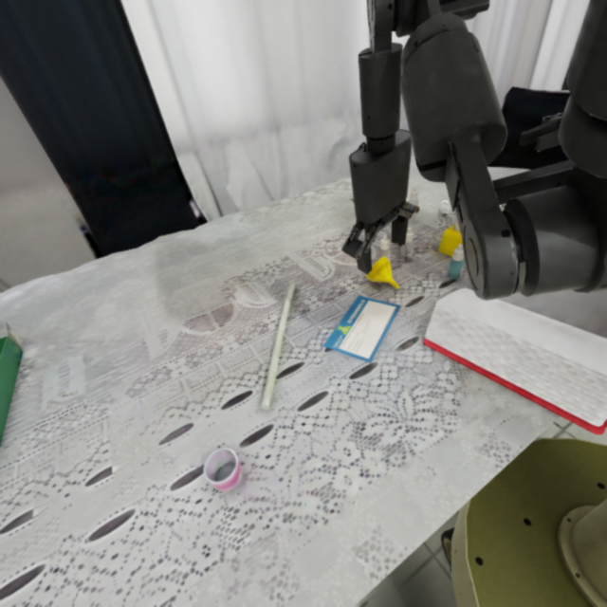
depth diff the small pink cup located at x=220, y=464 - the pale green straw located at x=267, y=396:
-2.3 inches
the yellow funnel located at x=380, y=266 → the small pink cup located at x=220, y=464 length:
16.0 inches
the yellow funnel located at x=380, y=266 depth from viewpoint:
22.3 inches
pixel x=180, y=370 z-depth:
19.2 inches
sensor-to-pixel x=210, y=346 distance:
20.5 inches
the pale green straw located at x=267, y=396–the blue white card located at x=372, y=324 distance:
8.3 inches
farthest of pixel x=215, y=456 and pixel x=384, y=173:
Pixel x=384, y=173
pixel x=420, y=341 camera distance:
18.5 inches
